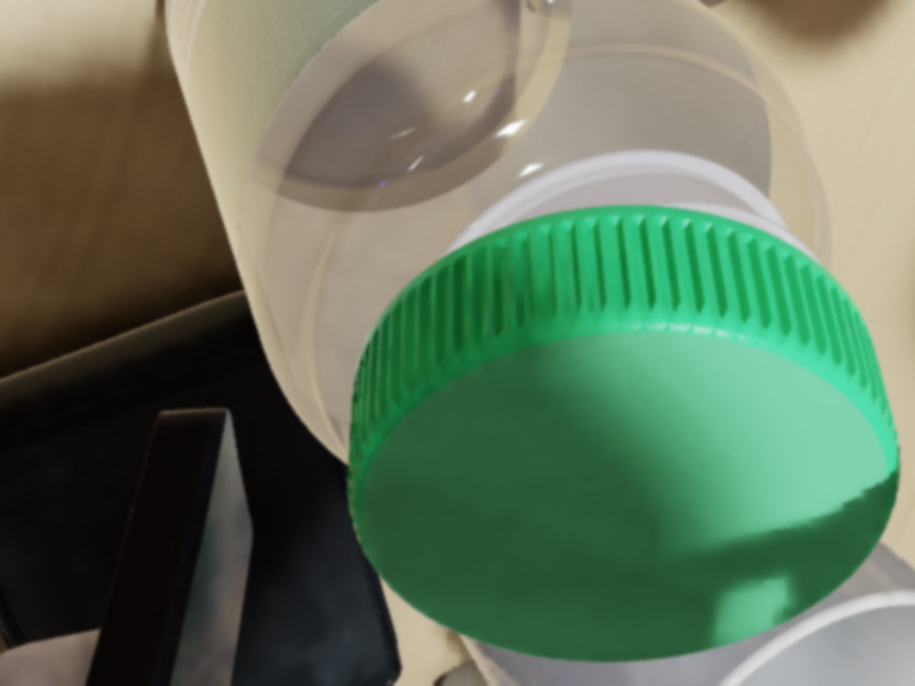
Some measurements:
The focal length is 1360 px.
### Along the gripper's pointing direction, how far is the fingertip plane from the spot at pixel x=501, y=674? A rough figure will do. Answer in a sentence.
In the pointing direction, the distance still to close between the jaws and the spot at pixel x=501, y=674 is 2 inches.

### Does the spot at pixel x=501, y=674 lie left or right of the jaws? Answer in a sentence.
To bring the tool in line with the spot at pixel x=501, y=674, nudge it left.

